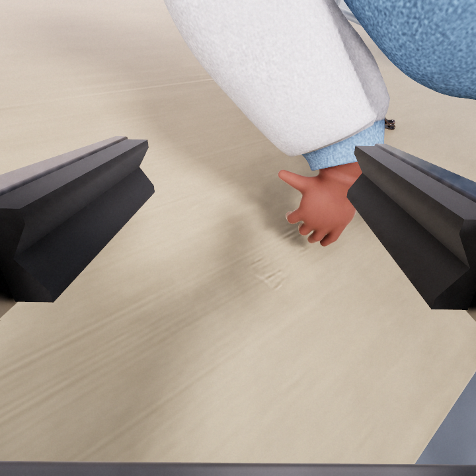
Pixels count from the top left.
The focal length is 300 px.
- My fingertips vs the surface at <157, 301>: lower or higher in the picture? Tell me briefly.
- In the picture, the fingertips appear higher than the surface at <157, 301>.
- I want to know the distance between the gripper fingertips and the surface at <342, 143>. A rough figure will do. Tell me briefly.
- About 0.06 m.
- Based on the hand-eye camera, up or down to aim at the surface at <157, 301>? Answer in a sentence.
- Nudge it down.
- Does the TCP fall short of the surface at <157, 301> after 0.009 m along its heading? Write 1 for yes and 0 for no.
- 1
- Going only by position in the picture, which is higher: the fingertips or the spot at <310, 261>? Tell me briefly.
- In the picture, the fingertips appear higher than the spot at <310, 261>.
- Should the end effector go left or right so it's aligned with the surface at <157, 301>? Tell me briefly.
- From what I can see, left.
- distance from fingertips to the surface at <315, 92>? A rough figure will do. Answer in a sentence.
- Distance is 0.05 m.
